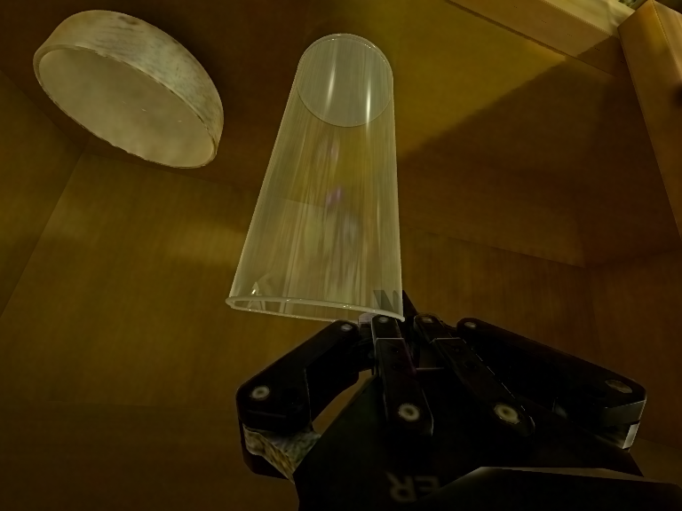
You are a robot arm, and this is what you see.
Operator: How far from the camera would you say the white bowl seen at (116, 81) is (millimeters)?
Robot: Roughly 215 mm.
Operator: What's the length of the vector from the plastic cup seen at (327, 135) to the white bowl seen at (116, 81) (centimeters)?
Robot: I get 20.6 cm.
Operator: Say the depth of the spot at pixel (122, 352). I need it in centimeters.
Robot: I'd estimate 29.6 cm.
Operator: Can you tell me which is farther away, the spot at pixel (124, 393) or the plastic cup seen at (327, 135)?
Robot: My answer is the spot at pixel (124, 393).
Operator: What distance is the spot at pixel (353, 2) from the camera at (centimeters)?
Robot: 16.0 cm or so.
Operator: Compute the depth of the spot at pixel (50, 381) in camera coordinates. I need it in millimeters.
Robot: Roughly 274 mm from the viewpoint.
